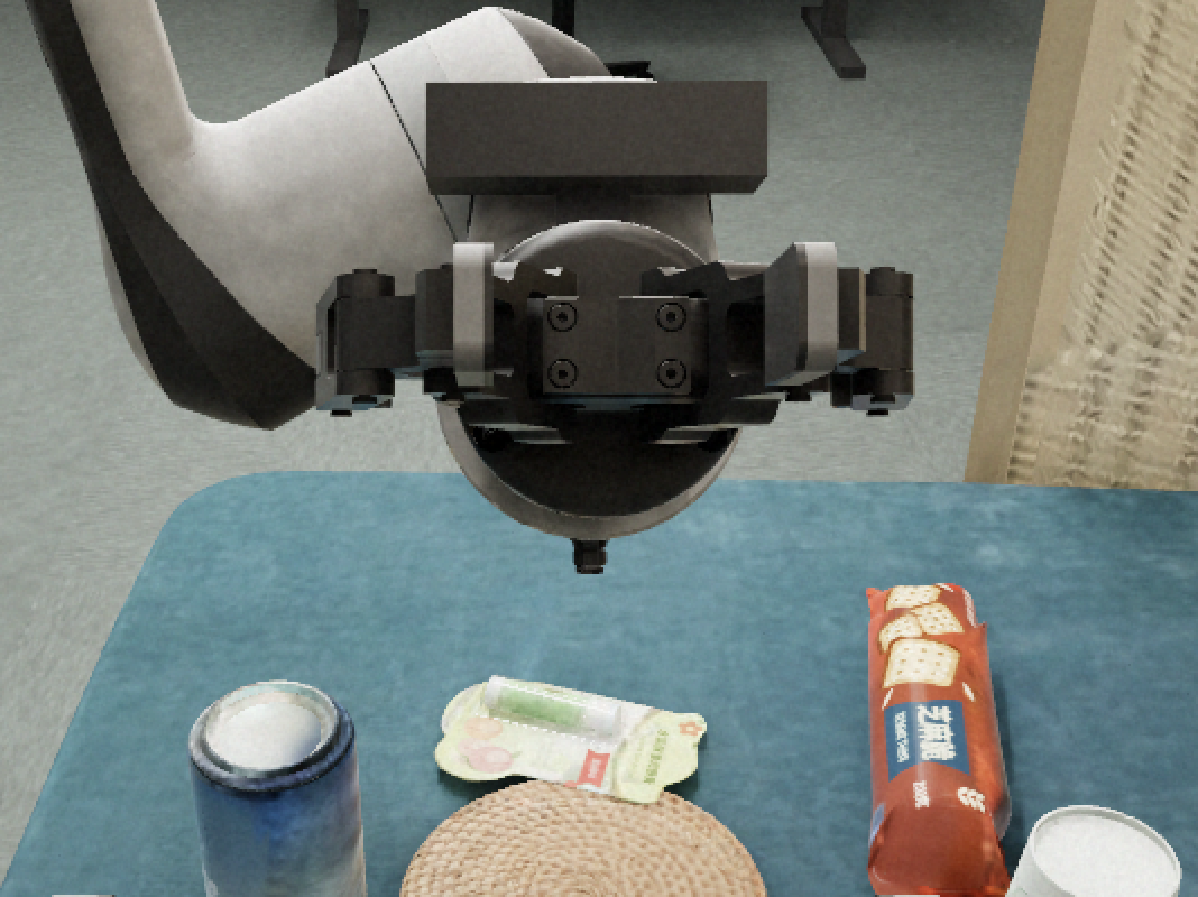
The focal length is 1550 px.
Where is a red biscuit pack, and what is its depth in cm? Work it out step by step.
Location: (934, 781)
Endpoints: (870, 746), (1000, 746)
Span in pixels = 1000 - 870 = 130 px
Physical span ≈ 5.6 cm
Distance = focal length * physical span / span in pixels = 1550 * 5.6 / 130 = 66.8 cm
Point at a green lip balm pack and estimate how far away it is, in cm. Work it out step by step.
Location: (517, 745)
Endpoints: (442, 719), (694, 769)
Span in pixels = sqrt((694 - 442)^2 + (769 - 719)^2) = 257 px
Physical span ≈ 12.5 cm
Distance = focal length * physical span / span in pixels = 1550 * 12.5 / 257 = 75.4 cm
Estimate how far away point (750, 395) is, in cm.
31.0
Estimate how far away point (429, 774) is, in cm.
73.6
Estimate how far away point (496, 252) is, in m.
0.437
